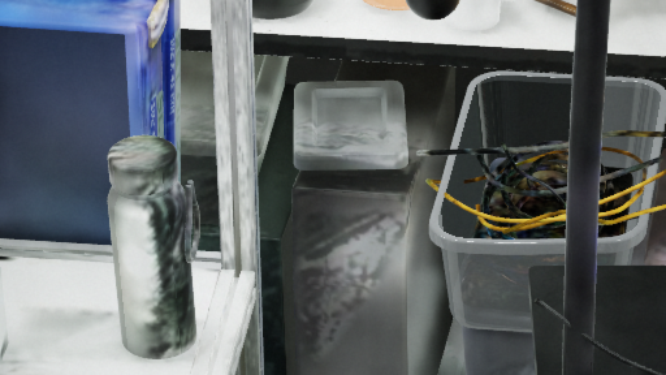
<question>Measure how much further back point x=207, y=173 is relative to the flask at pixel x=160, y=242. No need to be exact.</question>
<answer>0.6 m</answer>
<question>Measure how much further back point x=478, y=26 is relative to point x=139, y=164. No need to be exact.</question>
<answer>0.4 m</answer>
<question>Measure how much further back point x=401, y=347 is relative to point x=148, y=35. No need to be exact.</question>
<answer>0.6 m</answer>
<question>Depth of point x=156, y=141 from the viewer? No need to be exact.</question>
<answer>2.5 m</answer>
